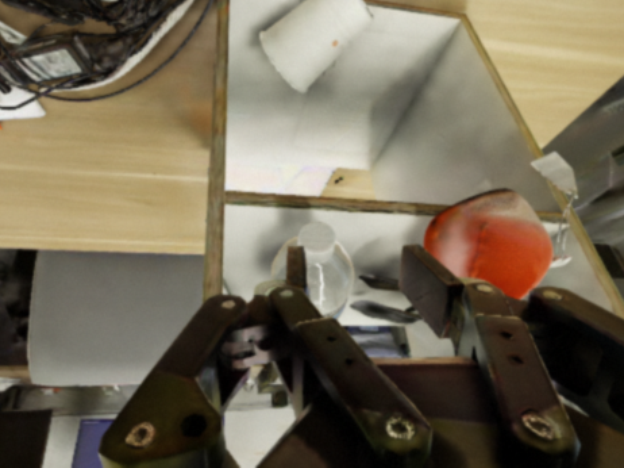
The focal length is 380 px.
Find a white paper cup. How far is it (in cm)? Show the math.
Pixel: (335, 3)
Opposite edges: (299, 5), (336, 56)
Apparent span = sqrt((336 - 299)**2 + (56 - 5)**2) = 63 px
Physical span ~ 6.8 cm
Distance from the camera = focal length * physical span / apparent span = 380 * 6.8 / 63 = 41.0 cm
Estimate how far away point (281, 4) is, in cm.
44.6
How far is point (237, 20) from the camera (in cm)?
46.1
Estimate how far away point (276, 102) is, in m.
0.570
